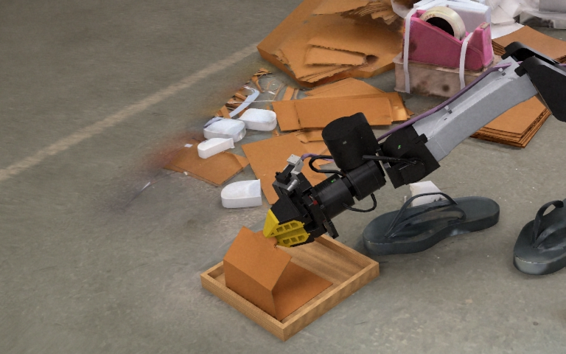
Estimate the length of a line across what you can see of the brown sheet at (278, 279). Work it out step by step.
Physical size ≈ 14.9 cm
Edges: (229, 247), (309, 300)
Size in the image = √((309 − 229)² + (300 − 247)²) = 96 px
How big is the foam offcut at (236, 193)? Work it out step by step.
Physical size ≈ 7.5 cm
Edges: (221, 195), (261, 192)
Size in the image = √((261 − 221)² + (195 − 192)²) = 40 px
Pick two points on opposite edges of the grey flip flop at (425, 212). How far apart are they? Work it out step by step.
Physical size ≈ 9.0 cm
Edges: (419, 194), (437, 243)
Size in the image = √((437 − 419)² + (243 − 194)²) = 52 px
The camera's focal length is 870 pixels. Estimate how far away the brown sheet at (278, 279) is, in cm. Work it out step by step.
Distance from the camera = focal length × physical size ÷ size in the image = 870 × 14.9 ÷ 96 = 135.0 cm
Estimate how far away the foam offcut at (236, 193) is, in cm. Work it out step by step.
Distance from the camera = focal length × physical size ÷ size in the image = 870 × 7.5 ÷ 40 = 163.1 cm
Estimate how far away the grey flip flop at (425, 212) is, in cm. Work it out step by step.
Distance from the camera = focal length × physical size ÷ size in the image = 870 × 9.0 ÷ 52 = 150.6 cm
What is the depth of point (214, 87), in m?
2.08
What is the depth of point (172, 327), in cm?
134.8
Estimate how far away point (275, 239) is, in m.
1.32
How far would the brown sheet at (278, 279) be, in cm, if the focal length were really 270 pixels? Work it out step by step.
Distance from the camera = focal length × physical size ÷ size in the image = 270 × 14.9 ÷ 96 = 41.9 cm
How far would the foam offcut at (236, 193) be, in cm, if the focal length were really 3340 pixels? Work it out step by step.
Distance from the camera = focal length × physical size ÷ size in the image = 3340 × 7.5 ÷ 40 = 626.2 cm
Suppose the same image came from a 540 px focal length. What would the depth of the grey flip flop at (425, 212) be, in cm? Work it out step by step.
Distance from the camera = focal length × physical size ÷ size in the image = 540 × 9.0 ÷ 52 = 93.5 cm
